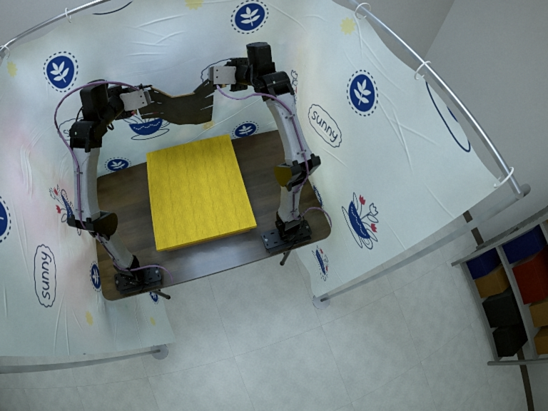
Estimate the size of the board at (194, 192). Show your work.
True size ≈ 38.8 cm
Edges: (150, 204), (243, 180)
Apparent size = sqrt((243 - 150)^2 + (204 - 180)^2) = 96 px
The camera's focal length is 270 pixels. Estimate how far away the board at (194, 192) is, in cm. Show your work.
Distance from the camera = focal length * true size / apparent size = 270 * 38.8 / 96 = 109.1 cm
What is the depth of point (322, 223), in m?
1.146
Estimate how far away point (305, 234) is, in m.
1.078
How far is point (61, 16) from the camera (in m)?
0.460
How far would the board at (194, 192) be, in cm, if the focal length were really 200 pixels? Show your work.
Distance from the camera = focal length * true size / apparent size = 200 * 38.8 / 96 = 80.8 cm
